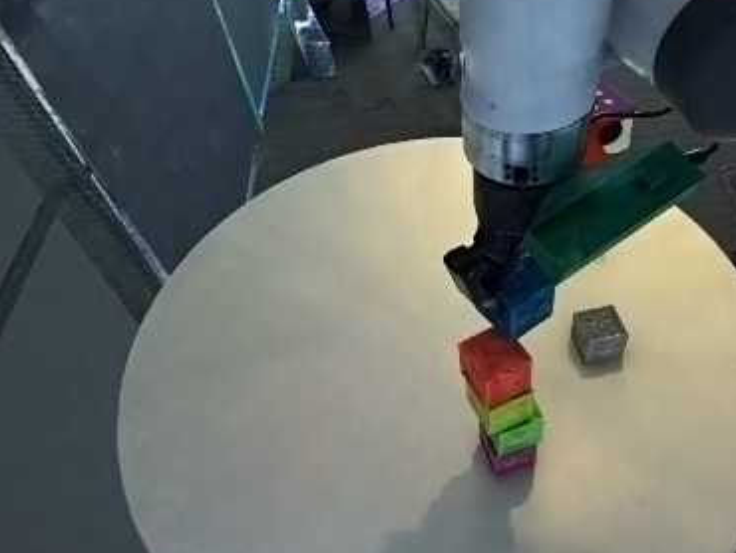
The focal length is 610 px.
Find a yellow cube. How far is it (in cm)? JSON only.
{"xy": [498, 422], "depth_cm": 65.2}
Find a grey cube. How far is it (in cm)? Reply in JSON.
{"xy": [587, 327], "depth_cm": 81.0}
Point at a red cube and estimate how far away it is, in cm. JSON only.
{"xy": [486, 359], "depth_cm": 60.0}
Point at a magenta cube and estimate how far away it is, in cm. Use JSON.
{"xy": [508, 464], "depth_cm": 72.8}
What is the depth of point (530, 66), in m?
0.34
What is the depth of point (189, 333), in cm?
93.0
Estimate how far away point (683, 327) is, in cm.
85.7
